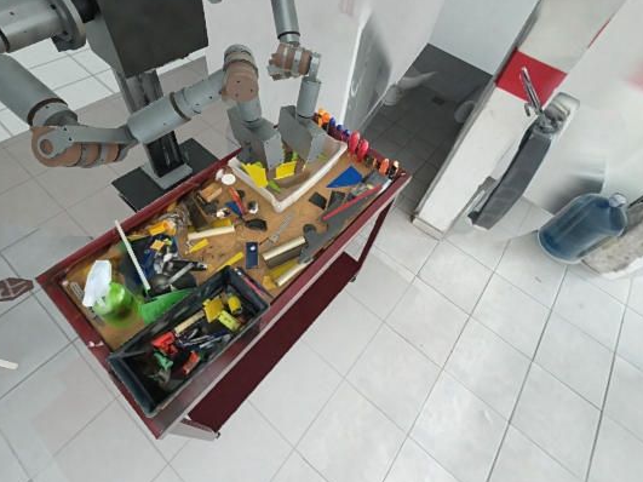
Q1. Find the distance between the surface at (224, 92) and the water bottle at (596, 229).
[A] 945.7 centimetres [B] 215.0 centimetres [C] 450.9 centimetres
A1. B

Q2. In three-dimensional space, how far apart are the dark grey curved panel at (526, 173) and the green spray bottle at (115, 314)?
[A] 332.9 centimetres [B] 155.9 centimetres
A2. B

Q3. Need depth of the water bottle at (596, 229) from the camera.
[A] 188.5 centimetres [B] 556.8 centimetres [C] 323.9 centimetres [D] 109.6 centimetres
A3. A

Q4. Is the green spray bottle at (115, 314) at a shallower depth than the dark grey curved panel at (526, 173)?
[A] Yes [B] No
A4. A

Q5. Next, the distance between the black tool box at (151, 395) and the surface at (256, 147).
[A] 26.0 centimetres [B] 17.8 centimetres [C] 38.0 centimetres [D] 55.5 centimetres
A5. D

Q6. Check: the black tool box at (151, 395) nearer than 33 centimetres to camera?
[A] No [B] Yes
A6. A

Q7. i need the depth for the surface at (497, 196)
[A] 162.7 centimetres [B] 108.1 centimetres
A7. A

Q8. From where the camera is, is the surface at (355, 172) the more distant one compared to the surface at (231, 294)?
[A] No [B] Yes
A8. B

